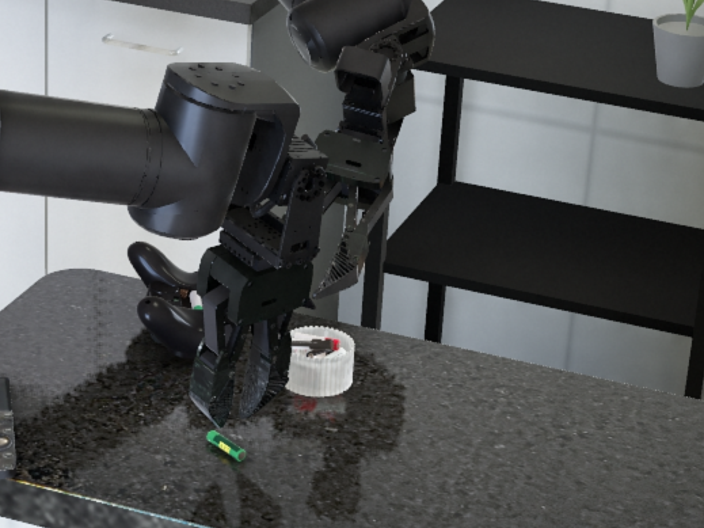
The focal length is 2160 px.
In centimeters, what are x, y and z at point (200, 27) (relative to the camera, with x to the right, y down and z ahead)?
(-25.0, -38.9, 356.3)

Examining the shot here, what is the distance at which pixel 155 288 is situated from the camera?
2073 millimetres

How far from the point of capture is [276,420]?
1.934 m

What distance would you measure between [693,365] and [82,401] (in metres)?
1.851

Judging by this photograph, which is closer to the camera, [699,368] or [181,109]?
[181,109]

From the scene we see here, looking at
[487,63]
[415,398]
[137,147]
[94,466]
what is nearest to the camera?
[137,147]

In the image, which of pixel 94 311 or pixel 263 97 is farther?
pixel 94 311

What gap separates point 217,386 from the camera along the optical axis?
71.03 inches

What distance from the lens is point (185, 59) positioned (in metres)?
3.595

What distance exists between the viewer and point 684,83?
353.2 cm

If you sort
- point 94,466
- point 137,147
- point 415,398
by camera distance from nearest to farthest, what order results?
point 137,147, point 94,466, point 415,398

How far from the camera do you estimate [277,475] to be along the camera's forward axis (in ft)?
6.058

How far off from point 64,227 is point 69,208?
4.0cm

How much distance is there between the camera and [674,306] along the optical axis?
3.666 meters

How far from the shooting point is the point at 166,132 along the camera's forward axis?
63.95 inches

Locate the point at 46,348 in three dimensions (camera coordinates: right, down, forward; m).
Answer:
(-0.287, 0.079, 2.033)

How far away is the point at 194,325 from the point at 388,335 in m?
0.201

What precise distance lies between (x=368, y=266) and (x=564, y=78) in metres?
0.492

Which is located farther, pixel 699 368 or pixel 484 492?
pixel 699 368

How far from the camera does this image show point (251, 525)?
1771 millimetres

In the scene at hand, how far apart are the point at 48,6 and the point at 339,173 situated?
5.414ft

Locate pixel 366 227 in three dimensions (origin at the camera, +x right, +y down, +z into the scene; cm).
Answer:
(1.4, -3.6, 209.7)

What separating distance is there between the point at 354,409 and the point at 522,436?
0.155 m
